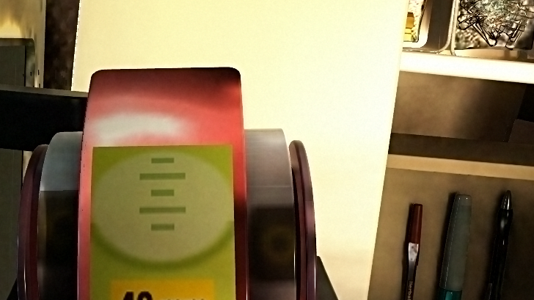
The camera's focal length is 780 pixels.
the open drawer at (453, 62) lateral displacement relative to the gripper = 181 mm to the right.
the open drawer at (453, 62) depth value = 524 mm.
